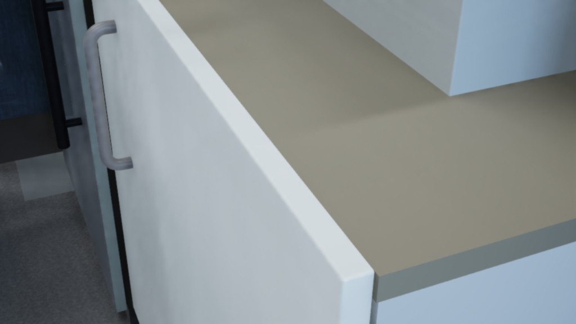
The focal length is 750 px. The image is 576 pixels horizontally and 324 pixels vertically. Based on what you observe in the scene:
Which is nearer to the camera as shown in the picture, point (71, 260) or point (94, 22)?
point (94, 22)

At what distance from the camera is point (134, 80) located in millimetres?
515

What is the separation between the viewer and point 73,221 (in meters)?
0.986

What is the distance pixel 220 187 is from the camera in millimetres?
358

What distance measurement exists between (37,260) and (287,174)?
0.707 m

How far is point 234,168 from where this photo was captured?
0.330 m

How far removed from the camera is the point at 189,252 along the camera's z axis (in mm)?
461

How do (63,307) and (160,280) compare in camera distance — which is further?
(63,307)

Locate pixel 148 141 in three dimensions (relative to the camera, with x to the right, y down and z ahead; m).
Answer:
(-0.095, -0.014, 0.513)

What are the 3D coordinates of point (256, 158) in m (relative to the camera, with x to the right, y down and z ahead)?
(-0.013, -0.001, 0.301)

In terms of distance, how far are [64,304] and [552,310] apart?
67.2cm

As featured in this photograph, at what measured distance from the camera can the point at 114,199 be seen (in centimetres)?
98.3

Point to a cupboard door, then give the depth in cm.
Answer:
[223, 227], 36.9 cm

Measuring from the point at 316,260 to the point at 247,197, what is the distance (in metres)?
0.070

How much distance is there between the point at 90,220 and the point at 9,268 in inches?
5.14

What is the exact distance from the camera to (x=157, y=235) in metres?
0.560

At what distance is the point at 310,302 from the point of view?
273 mm

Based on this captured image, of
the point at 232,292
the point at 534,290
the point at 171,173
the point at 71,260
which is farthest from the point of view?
the point at 71,260
